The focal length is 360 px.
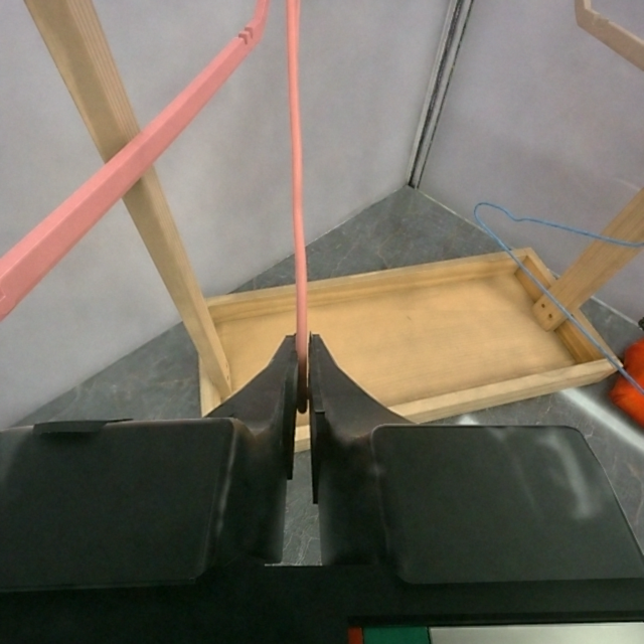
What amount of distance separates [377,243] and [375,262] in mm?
51

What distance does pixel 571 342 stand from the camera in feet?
1.814

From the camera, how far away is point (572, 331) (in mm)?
548

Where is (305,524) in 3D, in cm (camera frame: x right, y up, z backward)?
(-2.0, -23.8, -41.8)

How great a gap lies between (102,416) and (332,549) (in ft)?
1.694

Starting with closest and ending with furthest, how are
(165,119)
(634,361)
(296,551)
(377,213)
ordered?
(165,119) → (296,551) → (634,361) → (377,213)

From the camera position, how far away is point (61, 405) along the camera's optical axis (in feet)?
1.598

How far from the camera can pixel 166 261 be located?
27.2 centimetres

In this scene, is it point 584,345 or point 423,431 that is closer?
point 423,431

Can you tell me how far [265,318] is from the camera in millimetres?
575

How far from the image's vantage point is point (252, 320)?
57.2cm

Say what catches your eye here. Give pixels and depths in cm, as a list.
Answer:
- thick pink hanger (180, 113): 22.2 cm
- beige hanger (611, 38): 34.2 cm
- thin pink hanger (303, 404): 12.5 cm

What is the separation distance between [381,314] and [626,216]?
331 millimetres

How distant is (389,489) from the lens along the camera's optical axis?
3.0 cm

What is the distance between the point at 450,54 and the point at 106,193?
2.157ft

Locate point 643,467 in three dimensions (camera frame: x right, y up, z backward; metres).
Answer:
(0.424, -0.192, -0.469)

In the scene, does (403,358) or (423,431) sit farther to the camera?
(403,358)

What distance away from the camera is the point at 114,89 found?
0.629 feet
